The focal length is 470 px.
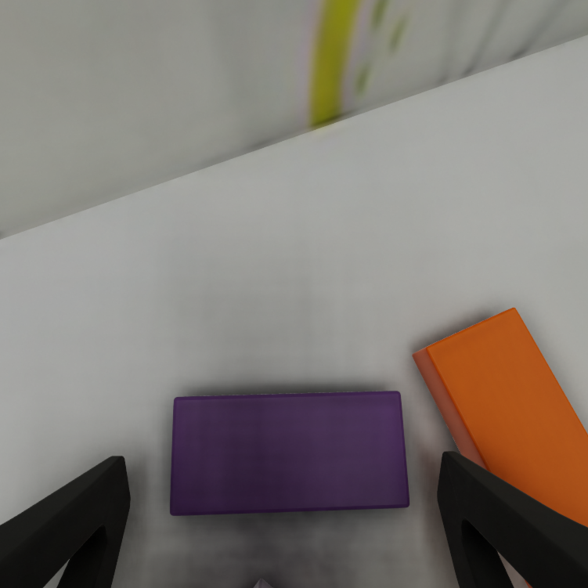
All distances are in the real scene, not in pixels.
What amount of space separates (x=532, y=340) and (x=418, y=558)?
65 mm

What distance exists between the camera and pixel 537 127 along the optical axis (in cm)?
16.0

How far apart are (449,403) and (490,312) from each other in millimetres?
35

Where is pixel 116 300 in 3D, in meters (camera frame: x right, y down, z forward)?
(-0.053, 0.002, 0.141)

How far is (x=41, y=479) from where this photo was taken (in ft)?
0.421

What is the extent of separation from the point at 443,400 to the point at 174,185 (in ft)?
0.339

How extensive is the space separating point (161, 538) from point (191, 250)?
0.265ft

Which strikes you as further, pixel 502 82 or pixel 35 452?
pixel 502 82

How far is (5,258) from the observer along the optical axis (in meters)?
0.144

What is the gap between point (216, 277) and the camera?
0.144m

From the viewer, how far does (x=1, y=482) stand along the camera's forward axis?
12.8 centimetres

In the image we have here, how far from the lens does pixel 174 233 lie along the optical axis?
0.483ft

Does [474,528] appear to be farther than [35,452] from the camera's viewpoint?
No

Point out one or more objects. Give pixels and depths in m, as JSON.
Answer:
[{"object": "purple block", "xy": [291, 474], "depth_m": 0.116}]

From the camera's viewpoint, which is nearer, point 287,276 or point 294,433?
point 294,433

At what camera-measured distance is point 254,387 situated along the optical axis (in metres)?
0.136

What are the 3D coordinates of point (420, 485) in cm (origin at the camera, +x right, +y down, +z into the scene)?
(3.5, 5.3, 13.0)

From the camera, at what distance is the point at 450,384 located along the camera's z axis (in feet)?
0.402
